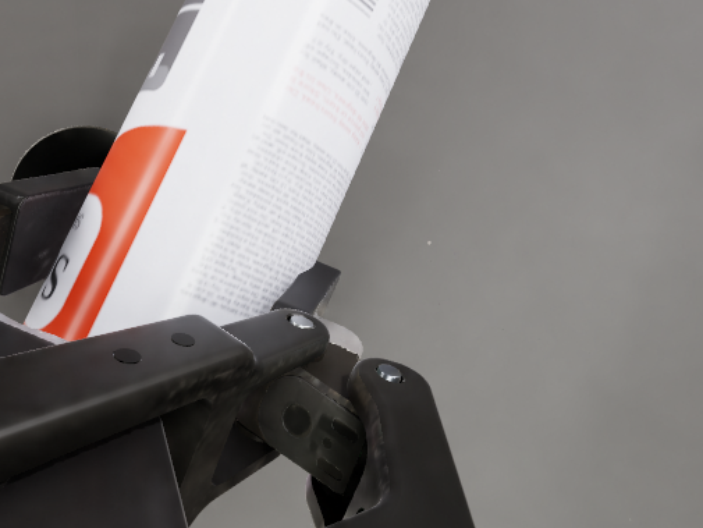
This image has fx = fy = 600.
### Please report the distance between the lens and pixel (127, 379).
7.0 cm.

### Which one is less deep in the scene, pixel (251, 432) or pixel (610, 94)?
Pixel (251, 432).

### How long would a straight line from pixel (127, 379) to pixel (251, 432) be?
4.5 cm.

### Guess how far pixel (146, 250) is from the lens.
12.2 cm.

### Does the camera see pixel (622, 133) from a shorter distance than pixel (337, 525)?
No.

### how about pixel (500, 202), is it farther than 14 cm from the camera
Yes.

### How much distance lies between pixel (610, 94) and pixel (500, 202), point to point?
7.4 cm.

